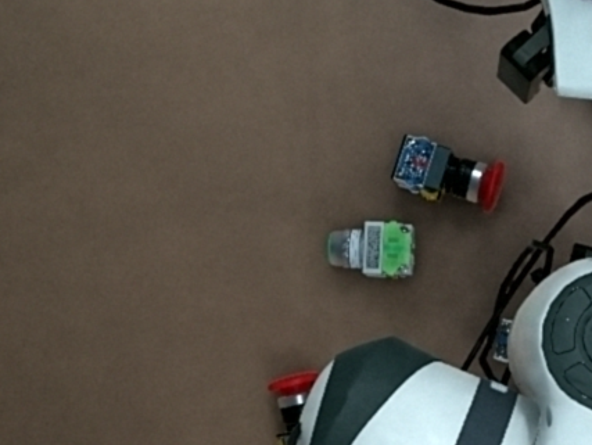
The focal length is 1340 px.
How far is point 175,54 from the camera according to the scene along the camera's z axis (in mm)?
1050

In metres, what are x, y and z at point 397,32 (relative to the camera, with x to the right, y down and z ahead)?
(0.078, -0.145, 1.025)

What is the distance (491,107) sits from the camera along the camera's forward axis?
1.006m

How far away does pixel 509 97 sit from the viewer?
3.296 feet

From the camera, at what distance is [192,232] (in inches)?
40.55

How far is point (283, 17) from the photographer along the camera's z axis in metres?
1.040

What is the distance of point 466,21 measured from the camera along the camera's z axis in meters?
1.017

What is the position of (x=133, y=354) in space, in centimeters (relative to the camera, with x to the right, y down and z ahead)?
(-12.2, 10.0, 102.5)

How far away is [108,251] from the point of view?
103.8 cm

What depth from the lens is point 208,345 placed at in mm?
1017

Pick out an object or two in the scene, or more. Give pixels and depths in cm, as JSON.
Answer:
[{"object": "green button", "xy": [384, 254], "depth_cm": 97.4}]
